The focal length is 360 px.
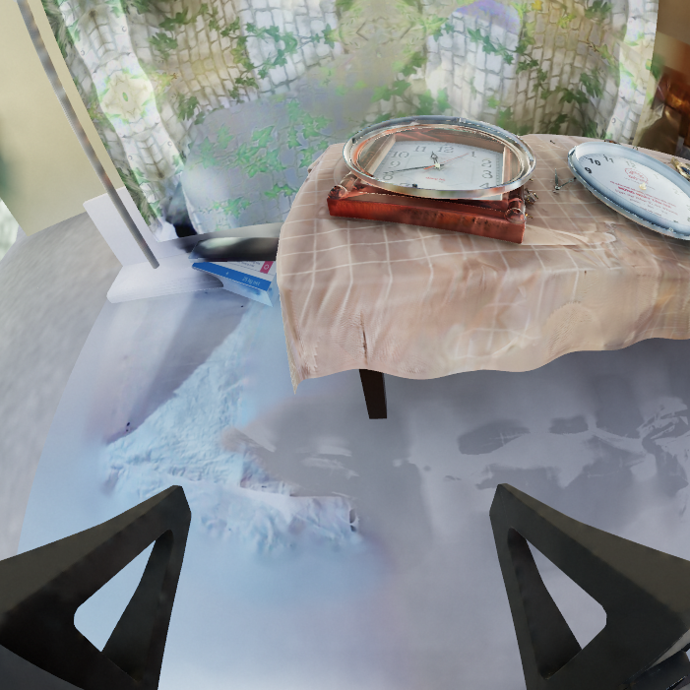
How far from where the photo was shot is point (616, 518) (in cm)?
56.5

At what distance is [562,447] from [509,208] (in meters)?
0.567

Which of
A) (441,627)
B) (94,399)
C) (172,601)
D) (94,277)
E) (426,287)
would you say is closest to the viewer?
(172,601)

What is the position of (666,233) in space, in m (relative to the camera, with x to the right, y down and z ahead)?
(0.449, -0.159, 0.351)

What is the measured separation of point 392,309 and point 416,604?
0.556m

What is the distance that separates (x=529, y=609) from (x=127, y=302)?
4.787 feet

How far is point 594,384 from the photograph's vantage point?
2.489 feet

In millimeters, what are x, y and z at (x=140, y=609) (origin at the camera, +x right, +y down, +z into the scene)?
(-58, 74, 71)

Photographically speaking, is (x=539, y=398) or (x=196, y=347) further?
(x=196, y=347)

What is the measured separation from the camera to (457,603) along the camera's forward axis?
54.4cm

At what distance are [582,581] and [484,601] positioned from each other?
0.686m

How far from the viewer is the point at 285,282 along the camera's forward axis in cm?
41.3

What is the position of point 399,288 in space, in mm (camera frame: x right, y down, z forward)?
(60, -63, 401)

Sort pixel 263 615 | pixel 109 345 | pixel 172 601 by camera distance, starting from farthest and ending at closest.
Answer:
pixel 109 345 > pixel 263 615 > pixel 172 601

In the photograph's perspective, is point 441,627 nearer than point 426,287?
No

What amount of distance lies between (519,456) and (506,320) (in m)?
0.426

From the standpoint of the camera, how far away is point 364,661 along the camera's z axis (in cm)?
50.0

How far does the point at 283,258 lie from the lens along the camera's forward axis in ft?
1.439

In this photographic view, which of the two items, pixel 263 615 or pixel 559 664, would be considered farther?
pixel 263 615

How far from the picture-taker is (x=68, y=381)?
1.028m

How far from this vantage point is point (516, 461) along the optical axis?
0.693m

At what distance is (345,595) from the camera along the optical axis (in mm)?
587

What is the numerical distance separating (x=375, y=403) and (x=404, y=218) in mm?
415
